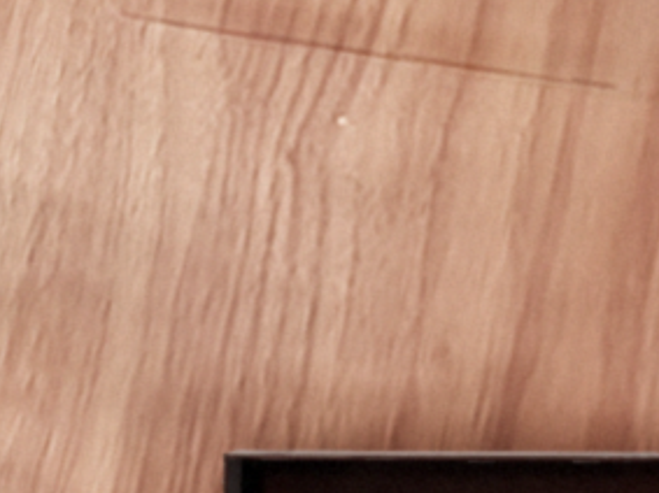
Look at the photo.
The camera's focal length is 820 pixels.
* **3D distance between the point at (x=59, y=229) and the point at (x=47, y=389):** 41 millimeters
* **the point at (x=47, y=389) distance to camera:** 205 millimeters
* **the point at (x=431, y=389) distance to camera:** 202 millimeters
